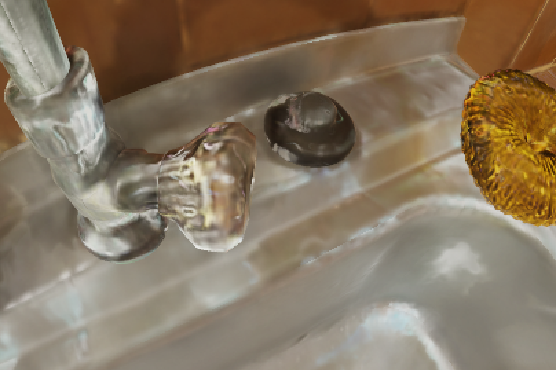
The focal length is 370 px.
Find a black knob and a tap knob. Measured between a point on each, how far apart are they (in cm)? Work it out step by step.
Black knob: pixel (315, 125), depth ~ 15.9 cm
Tap knob: pixel (220, 179), depth ~ 9.8 cm
Gap across the image ~ 4.9 cm
Depth gap = 15.9 - 9.8 = 6.1 cm
Straight-line distance = sqrt(gap across the image**2 + depth gap**2) = sqrt(4.9**2 + 6.1**2) = 7.8 cm
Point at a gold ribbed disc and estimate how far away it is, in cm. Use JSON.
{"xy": [509, 149], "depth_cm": 14.9}
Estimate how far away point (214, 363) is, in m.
0.226
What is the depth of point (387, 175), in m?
0.181
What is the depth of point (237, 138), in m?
0.105
